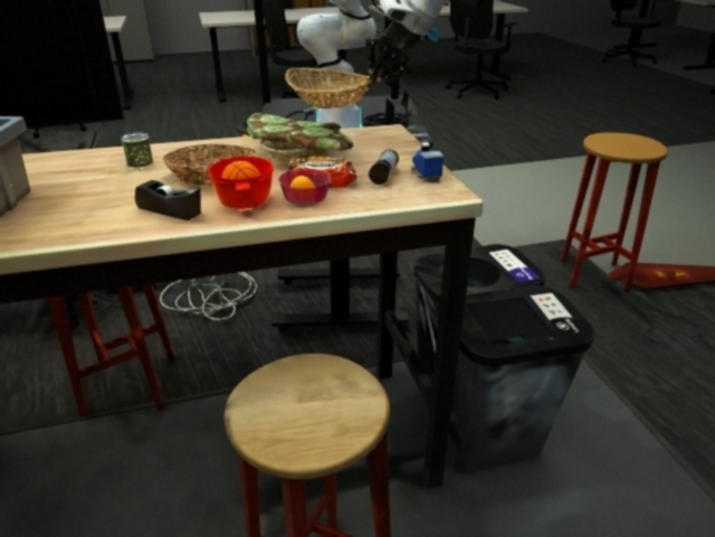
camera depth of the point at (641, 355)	238 cm.
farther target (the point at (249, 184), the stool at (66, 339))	The stool at (66, 339).
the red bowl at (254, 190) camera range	124 cm.
